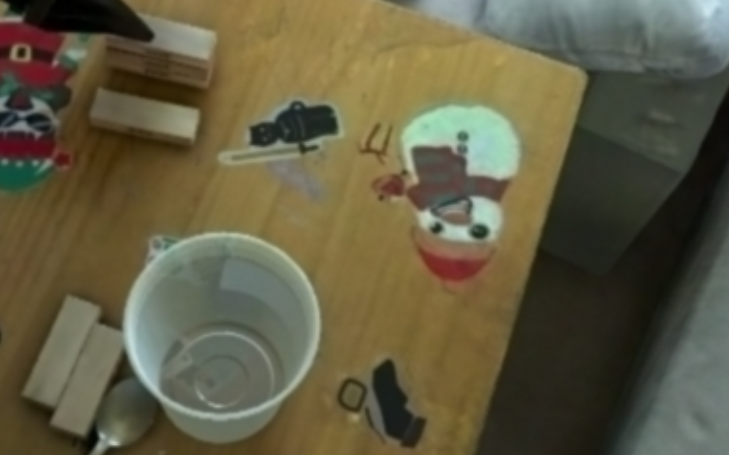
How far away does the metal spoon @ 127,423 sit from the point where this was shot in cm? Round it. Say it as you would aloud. Ninety-three centimetres
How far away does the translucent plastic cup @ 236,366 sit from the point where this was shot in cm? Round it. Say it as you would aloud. Ninety-five centimetres
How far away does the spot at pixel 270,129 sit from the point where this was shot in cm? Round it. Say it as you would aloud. One hundred three centimetres
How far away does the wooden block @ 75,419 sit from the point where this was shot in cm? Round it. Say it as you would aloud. Ninety-two centimetres
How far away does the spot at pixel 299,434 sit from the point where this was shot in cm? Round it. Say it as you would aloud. Ninety-four centimetres
